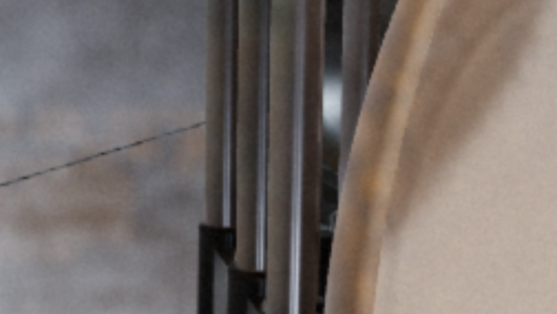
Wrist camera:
Question: Find the distance between the spot at pixel column 109, row 195 and the camera. (Unit: cm)
Answer: Approx. 38.7 centimeters

Question: Ranking the spot at pixel column 100, row 122 and the spot at pixel column 301, row 182 by distance from the camera, which comes out farther?
Answer: The spot at pixel column 100, row 122

Question: From where the camera sits, does the spot at pixel column 290, row 237 lie nearer than the spot at pixel column 144, row 286? Answer yes or no.
Answer: Yes

Question: Depth estimate for the spot at pixel column 421, row 171, please. (Unit: cm)
Answer: Approx. 20.5 centimeters

Question: In this picture, how far from the camera is the spot at pixel column 34, row 242? (Unit: cm)
Answer: Approx. 38.0 centimeters

Question: Find the real distance, not the image one, between the spot at pixel column 144, row 286 and the spot at pixel column 301, row 182. (Unit: cm)
Answer: Approx. 21.7 centimeters

